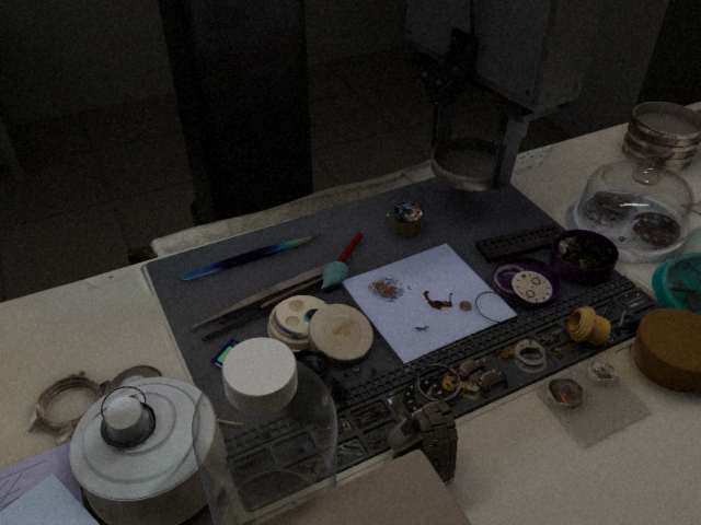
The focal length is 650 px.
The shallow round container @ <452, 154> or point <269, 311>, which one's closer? Point <269, 311>.
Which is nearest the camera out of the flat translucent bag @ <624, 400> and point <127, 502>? Point <127, 502>.
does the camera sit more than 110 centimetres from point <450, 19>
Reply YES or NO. NO.
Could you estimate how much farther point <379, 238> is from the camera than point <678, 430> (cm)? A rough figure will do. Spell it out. Fourteen centimetres.
